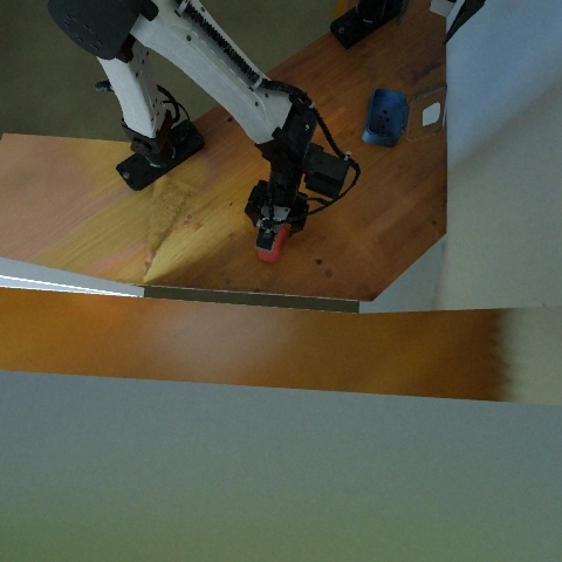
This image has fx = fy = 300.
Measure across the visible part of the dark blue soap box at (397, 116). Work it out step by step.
Actual size ≈ 17.7 cm
Edge pixels: (364, 119), (445, 112)
Apparent size = √((445 - 364)² + (119 - 112)²) = 81 px
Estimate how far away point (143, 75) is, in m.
0.41
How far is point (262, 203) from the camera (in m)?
0.55
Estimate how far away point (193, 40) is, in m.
0.31
